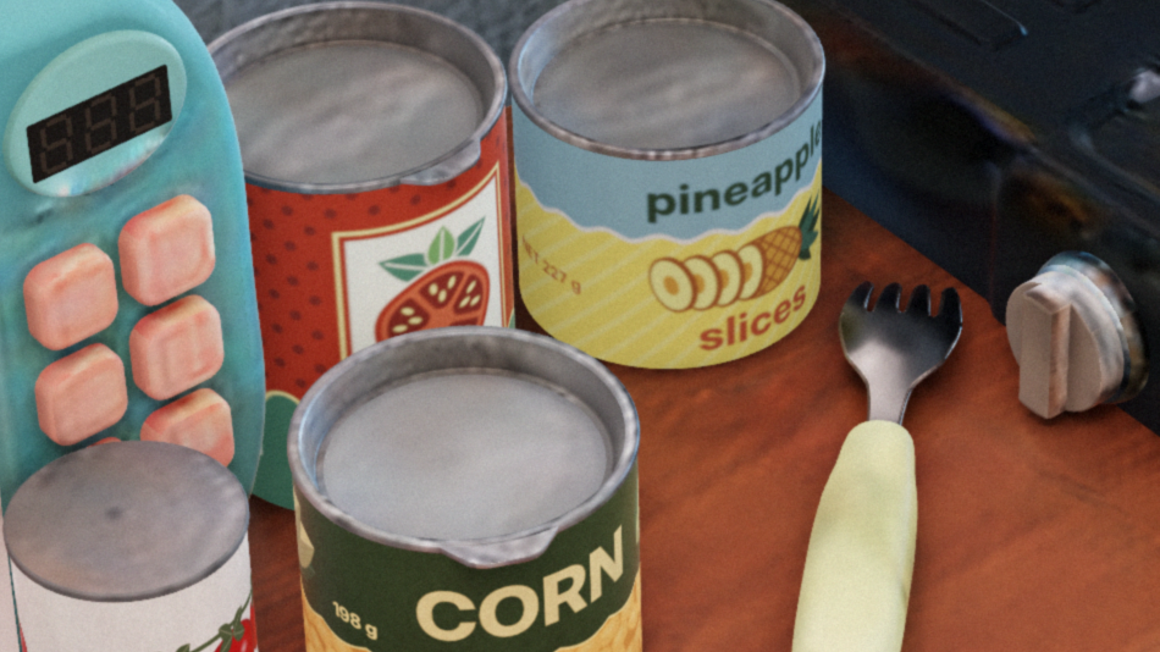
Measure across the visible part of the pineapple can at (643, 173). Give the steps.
Physical span ≈ 6.4 cm
Edge pixels: (515, 173), (821, 173)
Span in the image = 821 - 515 = 306 px
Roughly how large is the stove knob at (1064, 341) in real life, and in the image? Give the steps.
Physical span ≈ 3.0 cm
Edge pixels: (1052, 271), (1077, 411)
Span in the image = sqrt((1077 - 1052)^2 + (411 - 271)^2) = 142 px
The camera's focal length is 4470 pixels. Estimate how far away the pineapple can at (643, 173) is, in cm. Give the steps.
Depth = focal length * physical span / span in the image = 4470 * 6.4 / 306 = 93.5 cm
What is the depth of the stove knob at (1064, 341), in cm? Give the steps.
Depth = focal length * physical span / span in the image = 4470 * 3.0 / 142 = 94.4 cm
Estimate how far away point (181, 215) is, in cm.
82.5
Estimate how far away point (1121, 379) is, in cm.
91.2
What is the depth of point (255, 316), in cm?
85.8
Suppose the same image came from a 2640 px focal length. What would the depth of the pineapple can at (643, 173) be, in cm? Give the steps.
Depth = focal length * physical span / span in the image = 2640 * 6.4 / 306 = 55.2 cm
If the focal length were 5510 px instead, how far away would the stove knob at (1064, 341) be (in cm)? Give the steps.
Depth = focal length * physical span / span in the image = 5510 * 3.0 / 142 = 116.4 cm
